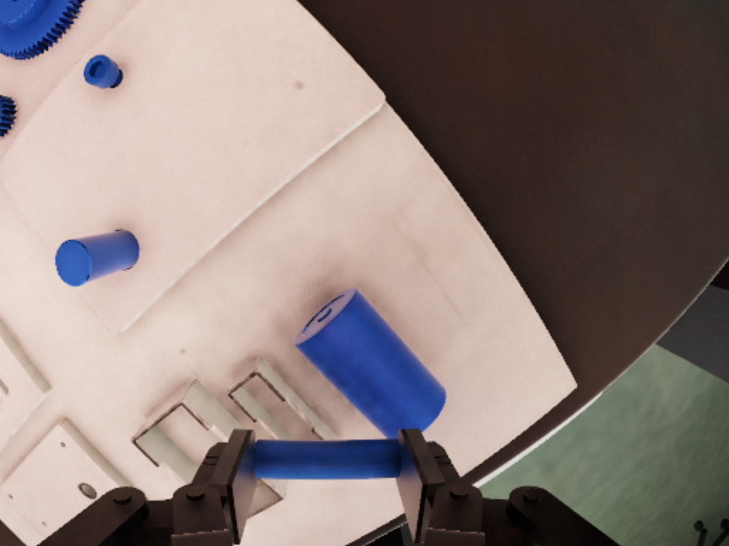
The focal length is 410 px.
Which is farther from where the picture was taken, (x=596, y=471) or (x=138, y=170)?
(x=596, y=471)

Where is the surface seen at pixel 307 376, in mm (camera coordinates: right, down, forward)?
(-25, 46, 174)

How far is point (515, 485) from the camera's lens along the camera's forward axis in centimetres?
108.3

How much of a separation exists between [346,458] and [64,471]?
174 millimetres

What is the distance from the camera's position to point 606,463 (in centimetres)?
110.9

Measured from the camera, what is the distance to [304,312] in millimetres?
169

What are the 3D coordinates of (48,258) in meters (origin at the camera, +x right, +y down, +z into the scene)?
(-0.151, -0.008, 0.153)

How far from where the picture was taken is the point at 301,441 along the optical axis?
128mm

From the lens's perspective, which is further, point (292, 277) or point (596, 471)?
point (596, 471)

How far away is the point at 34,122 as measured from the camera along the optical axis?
12.9cm

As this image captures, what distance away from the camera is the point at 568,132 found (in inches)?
6.82

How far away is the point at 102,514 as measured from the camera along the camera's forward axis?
2.66 inches

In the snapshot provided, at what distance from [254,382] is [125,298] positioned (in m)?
0.068

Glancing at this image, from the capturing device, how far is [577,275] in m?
0.190

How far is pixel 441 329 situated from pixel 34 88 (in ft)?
0.752

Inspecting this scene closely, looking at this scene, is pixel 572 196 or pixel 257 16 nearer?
pixel 257 16

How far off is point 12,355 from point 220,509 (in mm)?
166
